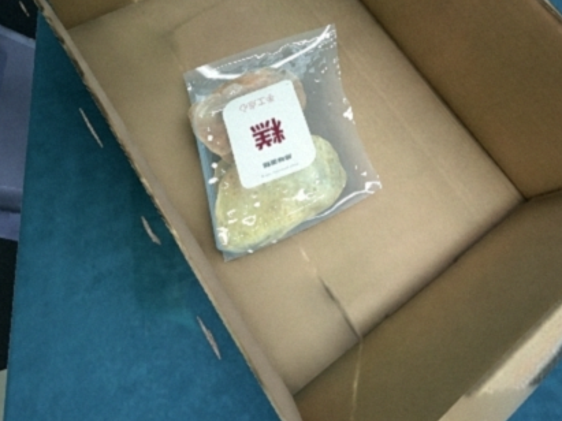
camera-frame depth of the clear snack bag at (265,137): 23.7 cm
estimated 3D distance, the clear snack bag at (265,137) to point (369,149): 10.4 cm
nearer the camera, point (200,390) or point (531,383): Point (531,383)
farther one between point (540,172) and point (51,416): Point (540,172)
